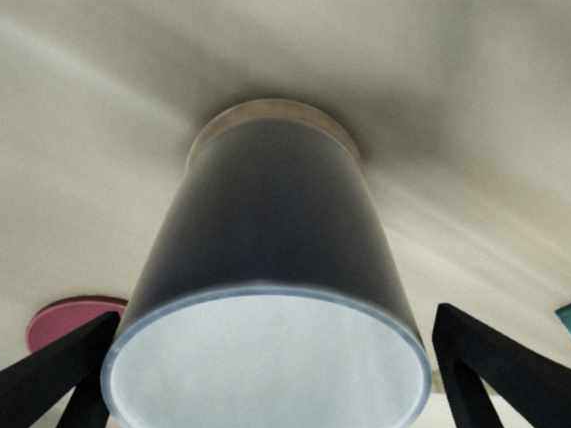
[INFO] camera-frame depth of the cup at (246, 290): 7.4 centimetres
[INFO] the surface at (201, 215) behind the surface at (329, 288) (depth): 2.3 centimetres
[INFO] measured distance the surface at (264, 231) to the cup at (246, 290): 1.7 centimetres
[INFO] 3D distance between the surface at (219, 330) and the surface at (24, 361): 7.9 centimetres
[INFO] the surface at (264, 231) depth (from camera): 8.7 centimetres
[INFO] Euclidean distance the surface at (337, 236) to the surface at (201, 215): 3.4 centimetres
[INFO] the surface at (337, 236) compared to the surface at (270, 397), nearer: The surface at (337, 236)
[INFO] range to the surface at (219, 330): 15.3 centimetres
